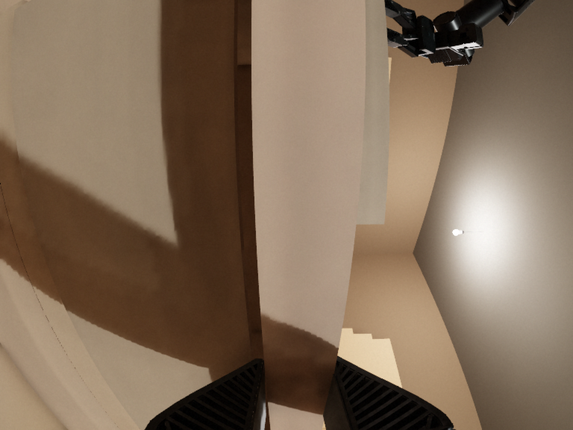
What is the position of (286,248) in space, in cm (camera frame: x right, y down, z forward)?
(0.0, 0.7, 6.0)

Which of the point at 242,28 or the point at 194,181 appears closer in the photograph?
the point at 194,181

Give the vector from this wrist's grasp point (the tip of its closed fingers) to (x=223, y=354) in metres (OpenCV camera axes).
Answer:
(-0.027, -0.008, 0.011)

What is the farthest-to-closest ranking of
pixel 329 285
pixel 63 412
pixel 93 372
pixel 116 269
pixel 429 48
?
pixel 429 48 > pixel 63 412 > pixel 93 372 > pixel 116 269 > pixel 329 285

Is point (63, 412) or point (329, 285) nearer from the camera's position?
point (329, 285)

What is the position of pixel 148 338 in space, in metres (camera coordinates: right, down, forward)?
(-0.054, 0.048, 0.097)

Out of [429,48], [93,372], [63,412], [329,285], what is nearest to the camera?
[329,285]

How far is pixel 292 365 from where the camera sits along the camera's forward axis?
75 millimetres

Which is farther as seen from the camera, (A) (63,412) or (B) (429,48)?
(B) (429,48)

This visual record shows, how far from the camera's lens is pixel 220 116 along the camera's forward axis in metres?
0.068

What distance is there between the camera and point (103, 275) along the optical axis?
0.086m

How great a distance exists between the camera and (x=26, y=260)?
87 mm

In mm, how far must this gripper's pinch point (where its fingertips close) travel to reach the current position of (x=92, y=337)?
90

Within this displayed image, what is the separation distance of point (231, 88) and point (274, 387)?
0.285 feet

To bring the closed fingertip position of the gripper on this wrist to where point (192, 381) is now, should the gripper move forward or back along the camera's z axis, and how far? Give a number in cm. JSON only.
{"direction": "forward", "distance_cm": 1.9}

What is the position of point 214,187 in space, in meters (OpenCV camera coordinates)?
(-0.019, -0.007, 0.075)

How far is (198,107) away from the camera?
0.067 metres

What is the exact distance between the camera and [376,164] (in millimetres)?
344

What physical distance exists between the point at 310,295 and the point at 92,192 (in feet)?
0.233

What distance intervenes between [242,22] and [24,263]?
0.150 metres

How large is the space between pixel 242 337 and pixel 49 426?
0.230 meters

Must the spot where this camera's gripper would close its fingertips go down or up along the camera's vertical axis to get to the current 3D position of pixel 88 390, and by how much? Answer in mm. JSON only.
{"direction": "down", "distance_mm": 43}

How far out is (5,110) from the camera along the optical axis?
0.212ft

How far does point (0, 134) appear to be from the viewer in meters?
0.068

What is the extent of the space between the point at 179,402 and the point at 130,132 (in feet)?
0.241

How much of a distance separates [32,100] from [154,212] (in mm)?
59

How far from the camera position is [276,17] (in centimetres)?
4.3
